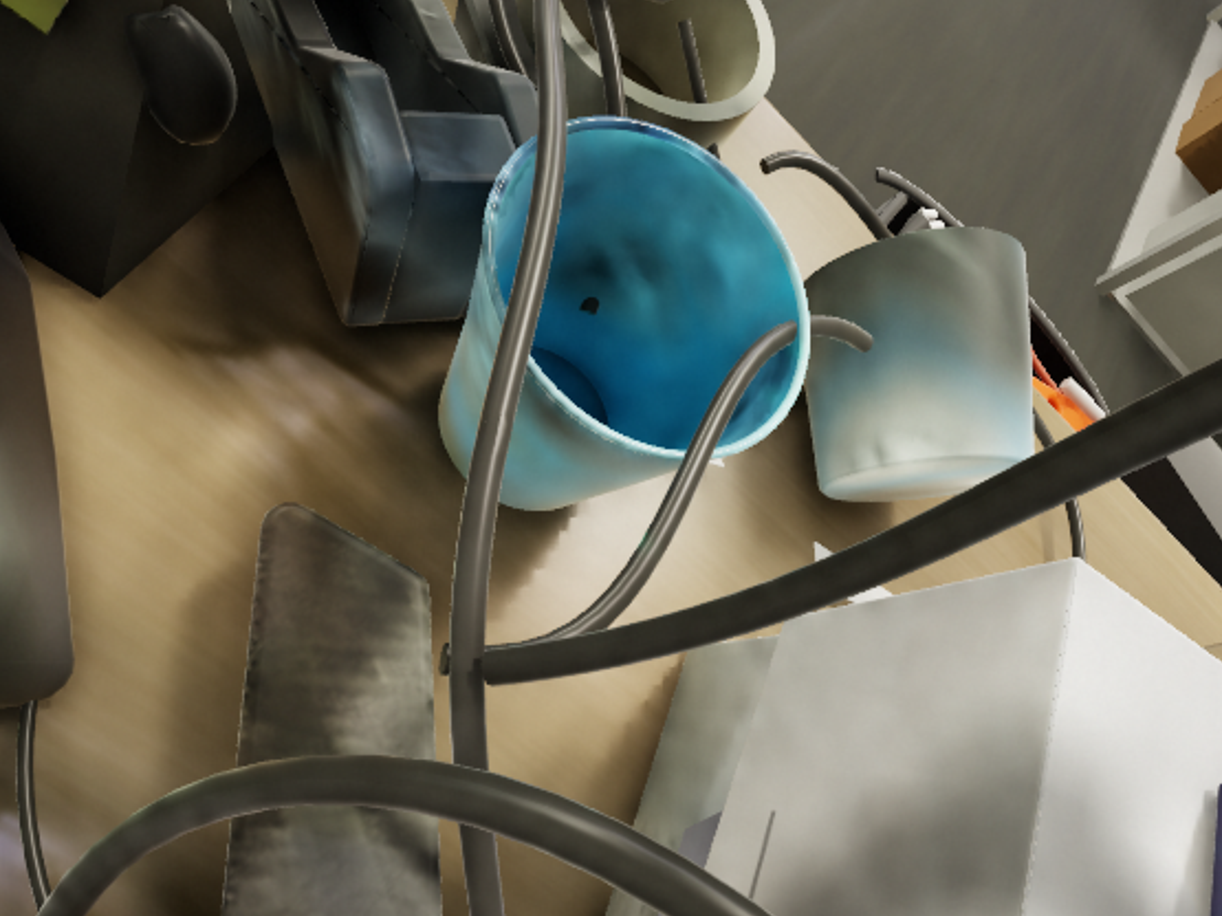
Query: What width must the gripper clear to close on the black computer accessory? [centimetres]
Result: Approximately 2.0 centimetres.
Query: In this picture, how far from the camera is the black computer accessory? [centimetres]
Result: About 16.2 centimetres from the camera.
